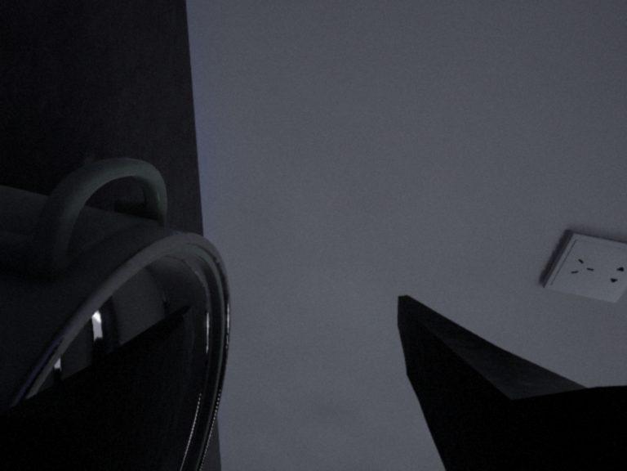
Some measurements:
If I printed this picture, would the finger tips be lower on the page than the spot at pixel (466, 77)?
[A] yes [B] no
A

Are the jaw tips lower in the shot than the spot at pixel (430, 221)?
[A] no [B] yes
B

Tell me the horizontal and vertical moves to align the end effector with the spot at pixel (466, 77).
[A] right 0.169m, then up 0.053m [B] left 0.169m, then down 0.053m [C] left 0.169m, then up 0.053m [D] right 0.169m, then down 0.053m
A

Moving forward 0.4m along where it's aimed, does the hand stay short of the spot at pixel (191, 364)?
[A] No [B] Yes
A

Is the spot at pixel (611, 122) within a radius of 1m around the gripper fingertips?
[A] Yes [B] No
A

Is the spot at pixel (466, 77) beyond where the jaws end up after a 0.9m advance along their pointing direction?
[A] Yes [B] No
B

